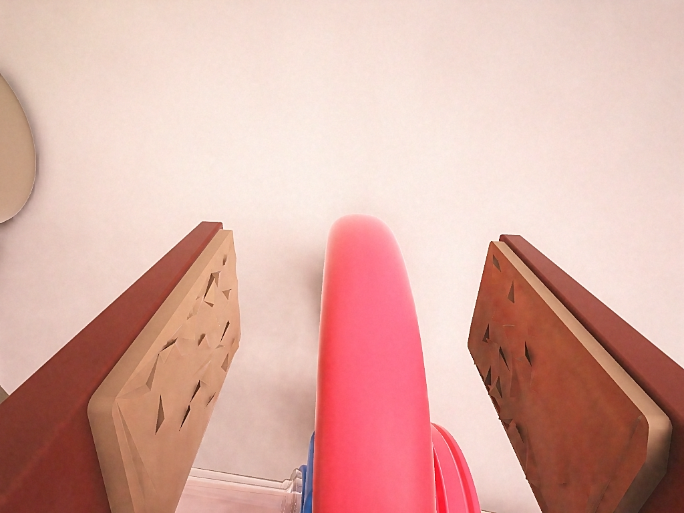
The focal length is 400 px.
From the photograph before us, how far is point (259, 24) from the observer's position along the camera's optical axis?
12.0 cm

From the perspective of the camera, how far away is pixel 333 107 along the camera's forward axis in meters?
0.122

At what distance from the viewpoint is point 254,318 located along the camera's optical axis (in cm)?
15.2

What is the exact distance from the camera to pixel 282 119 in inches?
4.99

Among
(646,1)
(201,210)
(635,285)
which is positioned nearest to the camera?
(646,1)

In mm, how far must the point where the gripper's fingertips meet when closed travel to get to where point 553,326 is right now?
33

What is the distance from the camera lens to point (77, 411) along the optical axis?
0.030 metres

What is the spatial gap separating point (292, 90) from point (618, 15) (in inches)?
3.50

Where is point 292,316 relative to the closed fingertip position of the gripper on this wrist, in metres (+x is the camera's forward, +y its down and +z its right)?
(0.077, 0.016, -0.022)

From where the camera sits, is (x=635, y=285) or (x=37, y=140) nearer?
(x=635, y=285)

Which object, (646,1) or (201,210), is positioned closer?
(646,1)

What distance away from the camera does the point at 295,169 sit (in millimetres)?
131

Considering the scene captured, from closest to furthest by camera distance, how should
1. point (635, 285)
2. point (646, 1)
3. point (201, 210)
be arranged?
point (646, 1), point (635, 285), point (201, 210)

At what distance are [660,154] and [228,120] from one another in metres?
0.127

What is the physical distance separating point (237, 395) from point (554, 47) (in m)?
0.164

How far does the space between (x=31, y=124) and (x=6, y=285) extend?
75mm

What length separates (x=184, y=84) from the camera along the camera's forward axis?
5.12 inches

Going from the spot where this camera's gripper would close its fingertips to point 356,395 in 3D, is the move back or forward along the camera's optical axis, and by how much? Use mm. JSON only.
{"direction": "back", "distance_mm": 25}

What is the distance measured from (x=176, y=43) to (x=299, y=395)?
13.3 centimetres

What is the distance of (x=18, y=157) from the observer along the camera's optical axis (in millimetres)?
141

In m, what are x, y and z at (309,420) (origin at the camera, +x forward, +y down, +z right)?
(0.162, 0.067, -0.013)

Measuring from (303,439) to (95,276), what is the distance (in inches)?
4.29

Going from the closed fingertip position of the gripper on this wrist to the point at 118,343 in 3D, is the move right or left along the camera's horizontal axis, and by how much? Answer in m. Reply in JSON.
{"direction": "left", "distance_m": 0.024}

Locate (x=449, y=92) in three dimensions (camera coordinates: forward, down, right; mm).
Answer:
(114, -47, 31)

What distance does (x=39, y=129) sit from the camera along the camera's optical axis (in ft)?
0.481

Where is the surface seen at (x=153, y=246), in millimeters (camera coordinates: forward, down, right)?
(152, -4, -72)
